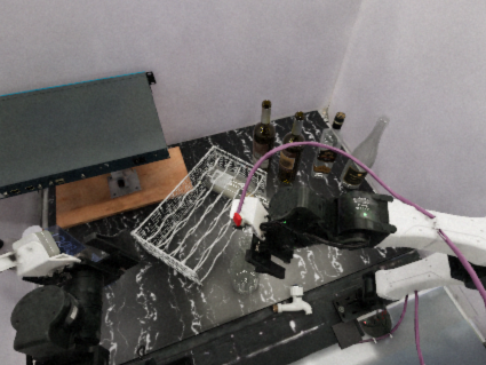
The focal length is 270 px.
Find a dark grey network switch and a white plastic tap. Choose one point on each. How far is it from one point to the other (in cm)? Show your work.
Dark grey network switch: pixel (119, 127), depth: about 67.7 cm
White plastic tap: pixel (302, 304), depth: about 75.8 cm
Difference in the image plane: about 67.1 cm
Depth difference = 75.8 - 67.7 = 8.1 cm
Total distance = sqrt(difference in the image plane^2 + depth difference^2) = sqrt(67.1^2 + 8.1^2) = 67.6 cm
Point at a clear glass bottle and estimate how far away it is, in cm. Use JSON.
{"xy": [361, 152], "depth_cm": 86.0}
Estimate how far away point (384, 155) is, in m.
0.908
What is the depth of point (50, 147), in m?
0.635
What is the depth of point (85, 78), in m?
0.758
